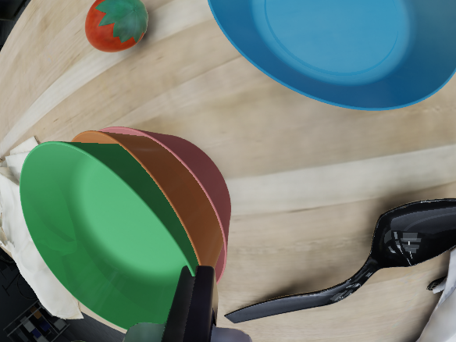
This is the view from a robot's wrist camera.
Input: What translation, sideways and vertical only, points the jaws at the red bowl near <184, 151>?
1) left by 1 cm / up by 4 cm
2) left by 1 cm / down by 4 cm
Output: 1
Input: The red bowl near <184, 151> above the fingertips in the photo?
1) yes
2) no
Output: 1
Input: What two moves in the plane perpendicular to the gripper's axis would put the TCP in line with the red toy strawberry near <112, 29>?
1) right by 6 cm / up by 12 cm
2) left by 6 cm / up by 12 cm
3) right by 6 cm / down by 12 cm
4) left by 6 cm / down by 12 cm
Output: 2
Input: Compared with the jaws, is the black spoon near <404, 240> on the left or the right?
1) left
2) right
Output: 2
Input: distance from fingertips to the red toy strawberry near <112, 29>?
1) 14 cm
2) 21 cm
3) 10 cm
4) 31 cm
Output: 1
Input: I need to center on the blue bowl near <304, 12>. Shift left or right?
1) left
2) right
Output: 2
